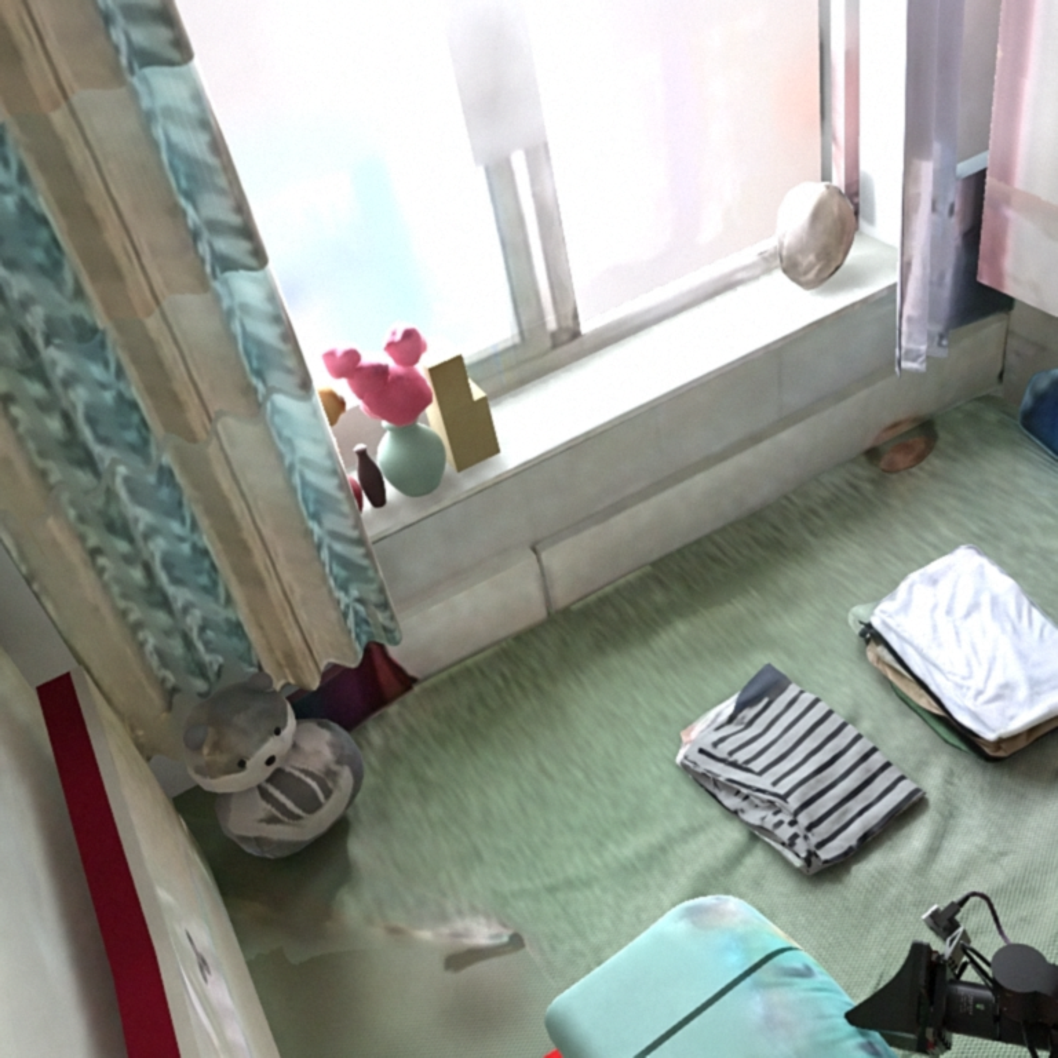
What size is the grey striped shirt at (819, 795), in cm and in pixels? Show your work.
Physical size ~ 32.5 cm
Edges: (730, 713), (868, 840)
Size in the image = sqrt((868 - 730)**2 + (840 - 713)**2) = 188 px
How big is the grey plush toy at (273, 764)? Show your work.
Physical size ~ 30.8 cm
Edges: (222, 687), (320, 835)
Size in the image = sqrt((320 - 222)**2 + (835 - 687)**2) = 178 px
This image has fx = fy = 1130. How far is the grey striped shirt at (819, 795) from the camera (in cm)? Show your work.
Distance = focal length * physical size / size in the image = 1130 * 32.5 / 188 = 195.3 cm
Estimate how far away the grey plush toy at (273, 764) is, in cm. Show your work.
Distance = focal length * physical size / size in the image = 1130 * 30.8 / 178 = 195.5 cm
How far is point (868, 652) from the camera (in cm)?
206.1
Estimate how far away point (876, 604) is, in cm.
208.9
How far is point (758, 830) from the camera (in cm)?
185.5
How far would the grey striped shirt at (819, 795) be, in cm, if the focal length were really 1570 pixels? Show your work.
Distance = focal length * physical size / size in the image = 1570 * 32.5 / 188 = 271.4 cm
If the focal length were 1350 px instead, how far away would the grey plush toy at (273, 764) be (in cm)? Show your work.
Distance = focal length * physical size / size in the image = 1350 * 30.8 / 178 = 233.6 cm
